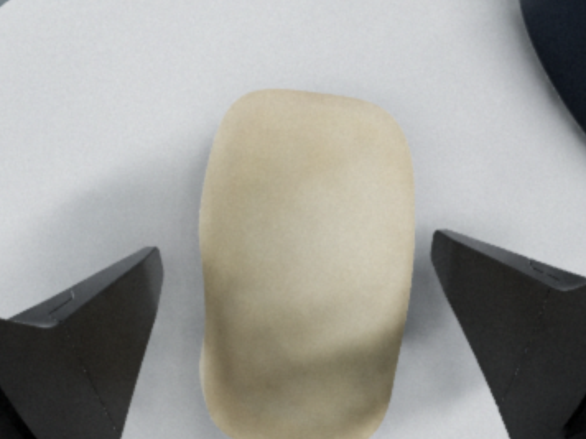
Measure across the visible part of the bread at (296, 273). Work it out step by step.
Actual size ≈ 5.6 cm
Edge pixels: (202, 273), (411, 273)
Size in pixels = 411 - 202 = 209 px
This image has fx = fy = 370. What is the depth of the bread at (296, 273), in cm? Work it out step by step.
Depth = focal length · actual size / size in pixels = 370 · 5.6 / 209 = 9.9 cm
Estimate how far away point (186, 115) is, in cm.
13.8
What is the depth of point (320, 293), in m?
0.088
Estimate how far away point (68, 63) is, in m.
0.144
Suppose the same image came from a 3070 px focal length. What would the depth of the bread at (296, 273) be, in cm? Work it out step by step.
Depth = focal length · actual size / size in pixels = 3070 · 5.6 / 209 = 82.3 cm
